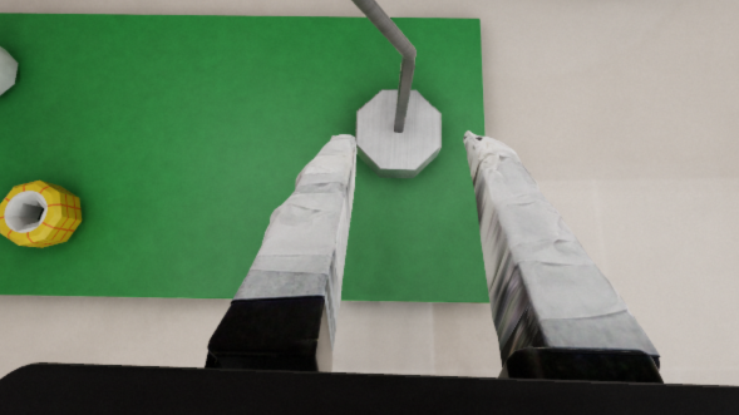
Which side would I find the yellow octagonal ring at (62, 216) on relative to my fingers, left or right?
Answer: From the hand's current position, the yellow octagonal ring at (62, 216) is to the left.
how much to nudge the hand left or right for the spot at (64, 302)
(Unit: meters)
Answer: The horizontal offset in the image from the tool tip to the spot at (64, 302) is 0.162 m to the left.
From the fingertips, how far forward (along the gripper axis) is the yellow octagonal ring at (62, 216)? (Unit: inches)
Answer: In the gripper's forward direction, the gap from the tips to the yellow octagonal ring at (62, 216) measures 1.0 in.
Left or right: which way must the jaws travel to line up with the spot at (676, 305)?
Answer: The spot at (676, 305) lies to the gripper's right.
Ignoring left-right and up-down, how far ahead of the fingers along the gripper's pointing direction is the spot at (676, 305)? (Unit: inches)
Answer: Looking down the gripper's axis, the fingertips are behind the spot at (676, 305) by 0.6 in.
